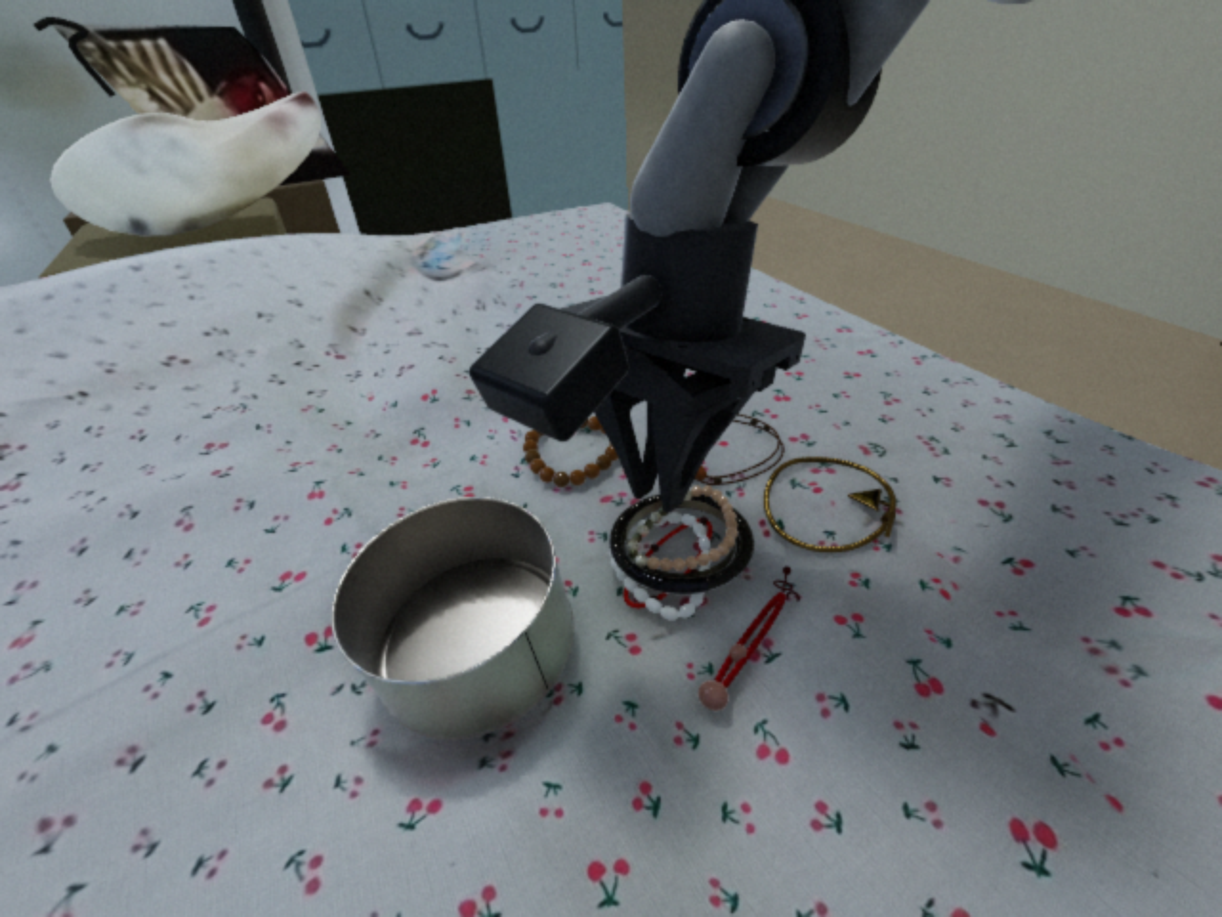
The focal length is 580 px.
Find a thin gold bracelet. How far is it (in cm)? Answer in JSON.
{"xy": [886, 518], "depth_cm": 31.8}
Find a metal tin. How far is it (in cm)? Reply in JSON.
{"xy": [459, 583], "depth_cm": 31.9}
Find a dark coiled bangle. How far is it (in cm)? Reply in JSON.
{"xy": [682, 585], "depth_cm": 29.4}
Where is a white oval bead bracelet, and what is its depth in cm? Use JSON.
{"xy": [665, 610], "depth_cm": 29.2}
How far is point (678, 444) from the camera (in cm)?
26.3
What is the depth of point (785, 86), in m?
0.184
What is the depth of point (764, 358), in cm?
23.8
